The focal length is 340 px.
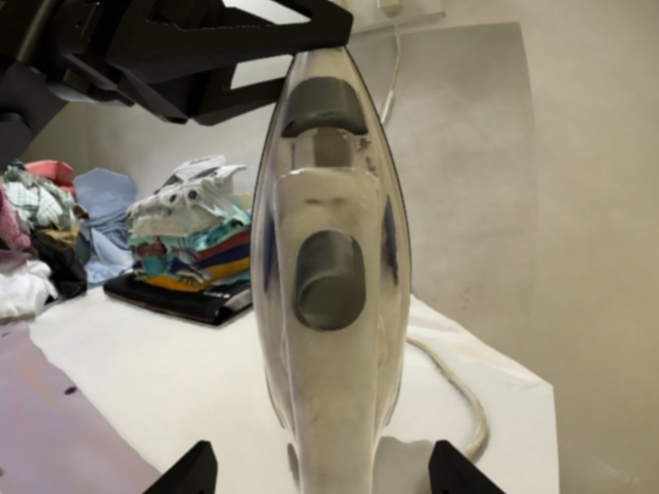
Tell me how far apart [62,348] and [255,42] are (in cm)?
47.0

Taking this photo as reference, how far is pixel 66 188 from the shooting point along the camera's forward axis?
2.318ft

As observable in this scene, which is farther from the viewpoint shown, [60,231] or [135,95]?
[60,231]

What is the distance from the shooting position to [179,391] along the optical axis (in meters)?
0.288

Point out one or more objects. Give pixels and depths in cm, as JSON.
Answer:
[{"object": "green plaid shirt", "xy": [25, 190], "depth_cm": 49.9}, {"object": "folded cream shirt", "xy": [186, 221], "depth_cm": 46.8}, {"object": "mustard garment", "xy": [61, 240], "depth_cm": 53.4}, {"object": "white steam iron", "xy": [350, 344], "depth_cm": 7.9}, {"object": "folded mint shirt", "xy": [201, 241], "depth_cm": 46.1}]

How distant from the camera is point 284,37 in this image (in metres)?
0.105

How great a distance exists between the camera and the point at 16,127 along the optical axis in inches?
5.24

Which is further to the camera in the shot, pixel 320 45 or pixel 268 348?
pixel 268 348

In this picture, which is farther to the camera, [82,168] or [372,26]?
[82,168]

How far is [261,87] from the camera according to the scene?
14.8cm

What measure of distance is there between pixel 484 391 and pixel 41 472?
1.195ft

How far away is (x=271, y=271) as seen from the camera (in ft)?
0.466

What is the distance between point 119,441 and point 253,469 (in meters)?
0.112

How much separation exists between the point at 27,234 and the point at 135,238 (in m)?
0.241

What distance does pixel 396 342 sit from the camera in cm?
16.5

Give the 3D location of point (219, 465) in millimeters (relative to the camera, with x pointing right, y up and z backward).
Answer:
(-76, -154, -199)

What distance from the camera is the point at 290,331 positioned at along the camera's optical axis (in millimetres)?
83

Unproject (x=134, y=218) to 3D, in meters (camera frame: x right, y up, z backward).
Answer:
(-0.335, 0.046, -0.527)
